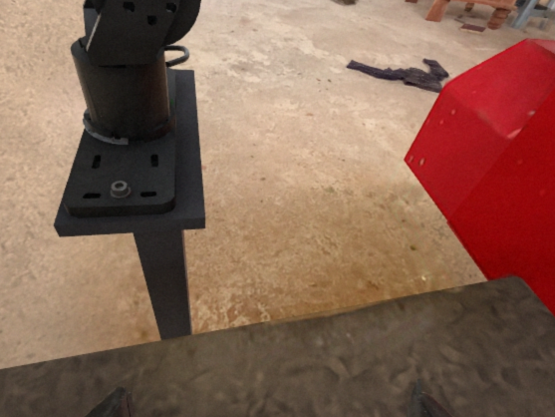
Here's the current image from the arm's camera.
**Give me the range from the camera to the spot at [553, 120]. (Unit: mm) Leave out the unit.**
317

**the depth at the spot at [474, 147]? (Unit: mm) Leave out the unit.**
405

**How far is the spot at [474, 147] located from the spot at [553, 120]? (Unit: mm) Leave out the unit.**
91

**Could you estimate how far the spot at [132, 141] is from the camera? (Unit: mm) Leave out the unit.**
253

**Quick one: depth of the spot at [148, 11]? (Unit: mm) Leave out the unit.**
188

